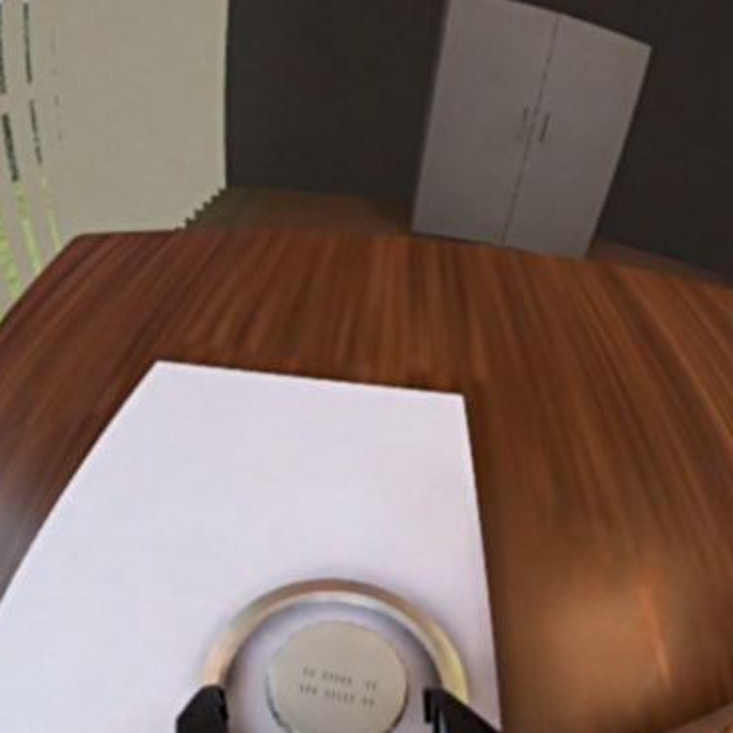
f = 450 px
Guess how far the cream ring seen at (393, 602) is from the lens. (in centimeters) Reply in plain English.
The z-distance from the camera to the cream ring seen at (393, 602) is 15.2 cm.
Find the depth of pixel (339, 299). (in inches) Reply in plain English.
From where the picture was taken, pixel (339, 299) is about 12.6 in away.
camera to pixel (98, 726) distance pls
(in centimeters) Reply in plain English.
From the viewpoint of this photo, pixel (98, 726) is 10.8 cm away.
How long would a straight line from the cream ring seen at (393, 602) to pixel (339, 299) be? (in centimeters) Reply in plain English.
The cream ring seen at (393, 602) and pixel (339, 299) are 21.8 cm apart.
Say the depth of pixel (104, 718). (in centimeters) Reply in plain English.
In camera coordinates, pixel (104, 718) has a depth of 11.1 cm.
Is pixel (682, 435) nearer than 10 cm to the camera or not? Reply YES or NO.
NO
